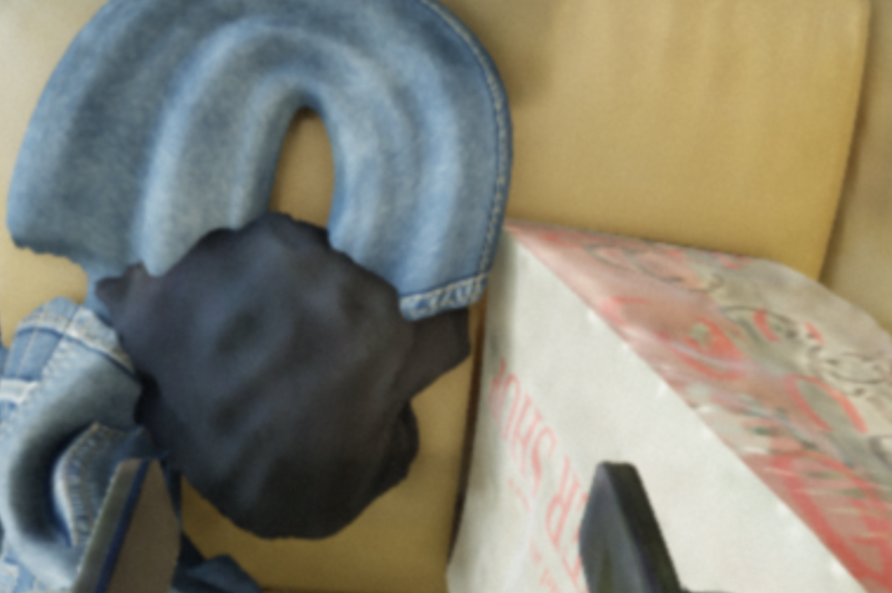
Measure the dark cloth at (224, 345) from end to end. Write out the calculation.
Physical size ≈ 21.4 cm
Endpoints: (101, 278), (416, 451)
Size in the image = √((416 − 101)² + (451 − 278)²) = 359 px
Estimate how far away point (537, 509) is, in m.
0.314
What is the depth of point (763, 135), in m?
0.370
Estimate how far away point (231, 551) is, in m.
0.505
